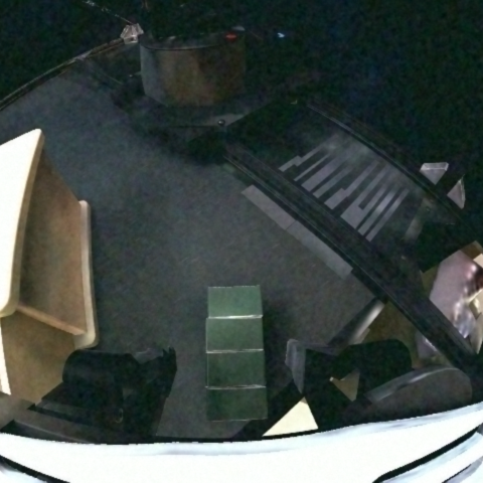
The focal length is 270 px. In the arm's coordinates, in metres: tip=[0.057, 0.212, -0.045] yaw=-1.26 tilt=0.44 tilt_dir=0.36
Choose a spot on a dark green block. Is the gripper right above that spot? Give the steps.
Dark green block: pixel (244, 370)
Going straight down, the gripper lands at: (231, 358)
Gap right in the picture ≈ 0.008 m
Gap up in the picture ≈ -0.008 m
Picture right, in the arm's axes = (cos(yaw), sin(yaw)) = (cos(-1.26), sin(-1.26)) = (0.306, -0.952)
Picture up, in the arm's axes = (-sin(yaw), cos(yaw)) = (0.952, 0.306)
Move = gap right × picture right + gap up × picture up = 0.008 × (0.306, -0.952) + (-0.008) × (0.952, 0.306) = (-0.005, -0.010) m
New position = tip + move = (0.057, 0.212) + (-0.005, -0.010) = (0.052, 0.202) m
Distance to move = √((-0.005)² + (-0.010)²) = 0.011 m
Lined up (within 0.02 m)? 0.011 < 0.02, so yes
